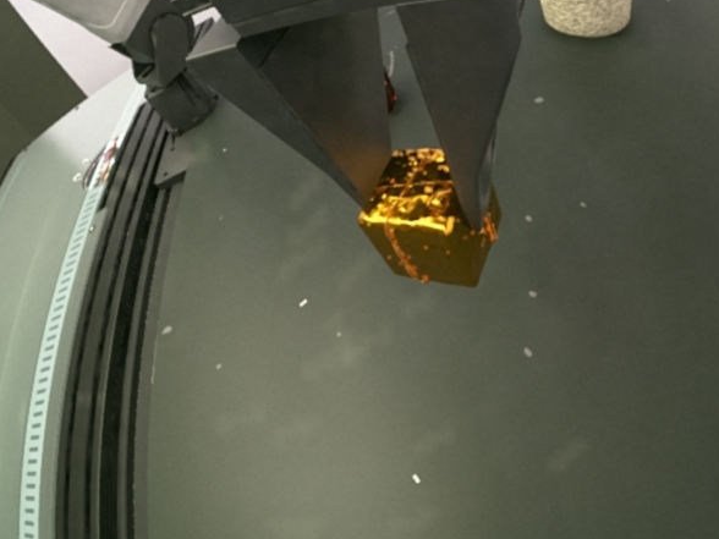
[INFO] the surface at (654, 21) distance from viewpoint: 28.2 centimetres.
[INFO] depth reading for the gold gift box ornament at (423, 196): 12.7 centimetres.
[INFO] depth reading for the surface at (421, 203): 12.7 centimetres.
[INFO] the surface at (93, 378) rearward offset from the surface at (423, 454): 10.9 centimetres.
[INFO] the surface at (324, 88) distance to camera: 11.4 centimetres.
[INFO] range to the surface at (298, 498): 20.5 centimetres.
[INFO] range the surface at (654, 21) to the gold gift box ornament at (423, 196): 33.9 centimetres.
